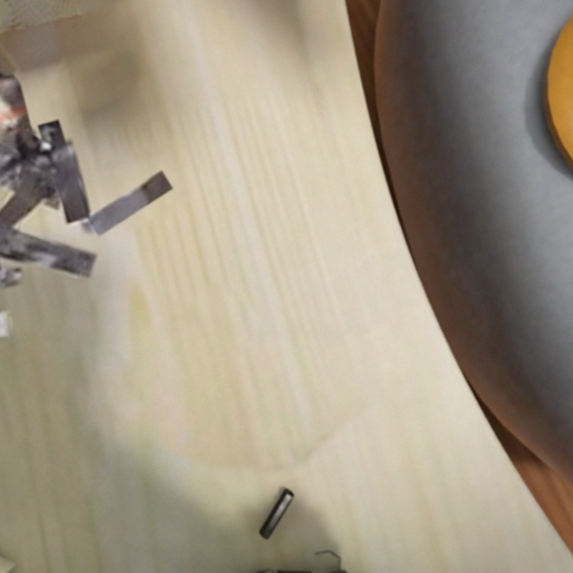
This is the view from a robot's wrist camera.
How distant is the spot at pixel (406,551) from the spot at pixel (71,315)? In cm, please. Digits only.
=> 14.7
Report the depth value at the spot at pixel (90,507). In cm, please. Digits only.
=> 18.5
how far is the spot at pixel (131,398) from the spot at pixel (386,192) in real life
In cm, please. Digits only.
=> 12.1
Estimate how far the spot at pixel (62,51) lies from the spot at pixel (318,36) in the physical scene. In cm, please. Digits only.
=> 10.0
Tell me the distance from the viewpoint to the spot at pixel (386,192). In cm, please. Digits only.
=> 18.4
